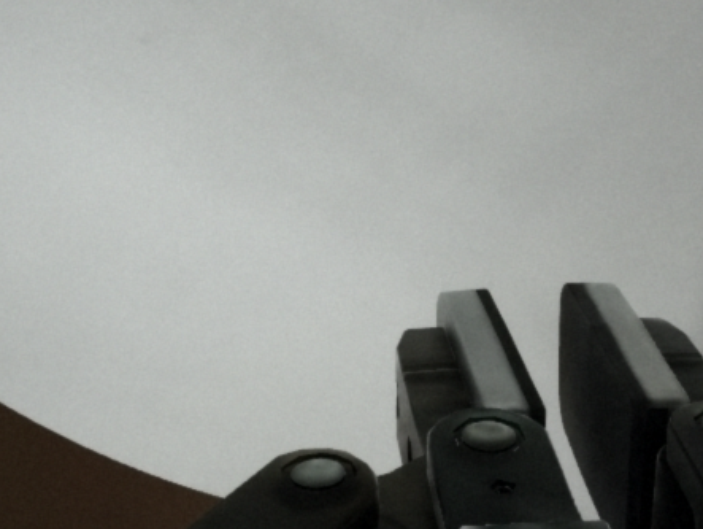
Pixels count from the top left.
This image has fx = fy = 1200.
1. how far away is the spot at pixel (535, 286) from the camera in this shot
59.5 cm
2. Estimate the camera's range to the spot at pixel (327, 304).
58.0 cm
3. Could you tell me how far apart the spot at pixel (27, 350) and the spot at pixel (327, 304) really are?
14.7 cm
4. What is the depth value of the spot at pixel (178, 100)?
48.8 cm
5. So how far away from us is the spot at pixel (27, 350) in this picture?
56.8 cm
